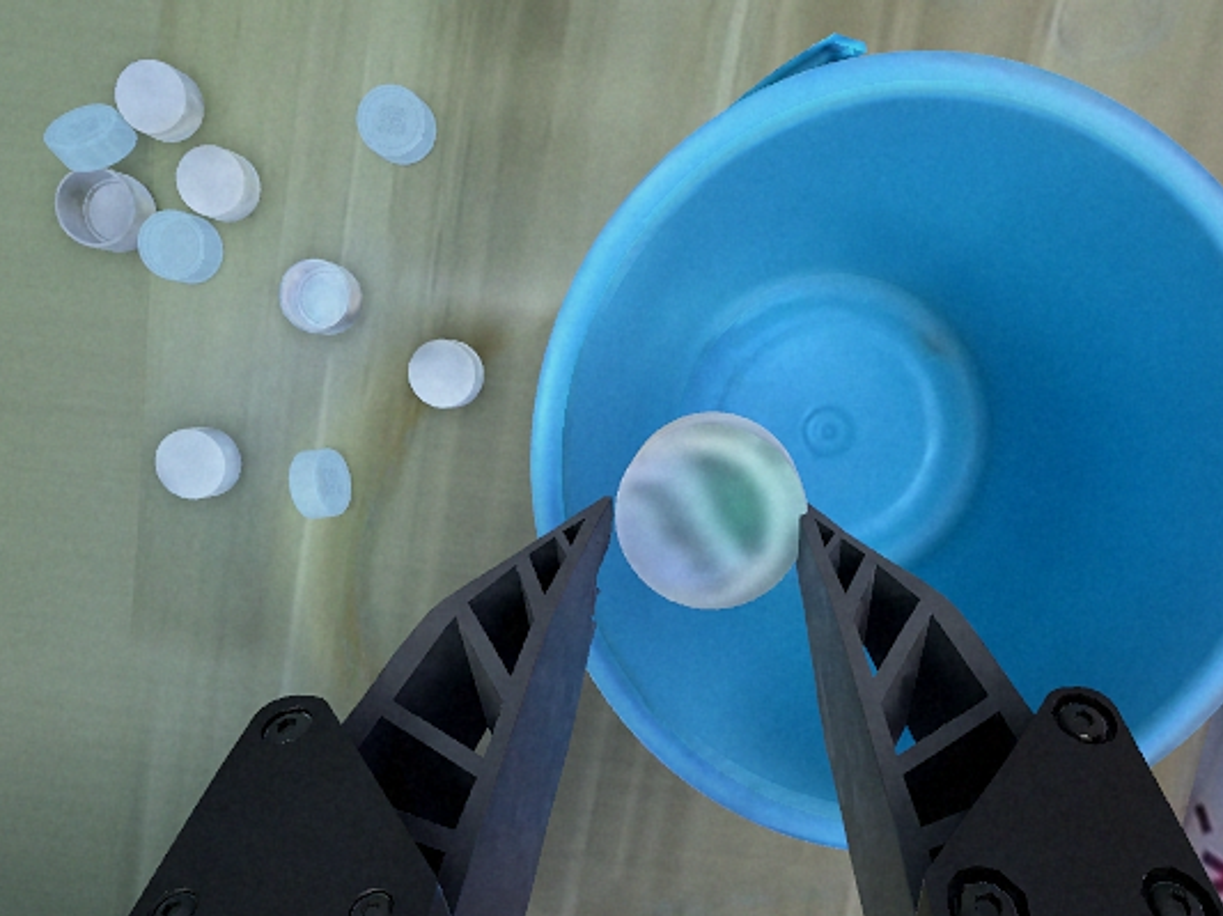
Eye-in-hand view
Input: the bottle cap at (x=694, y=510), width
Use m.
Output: about 0.031 meters
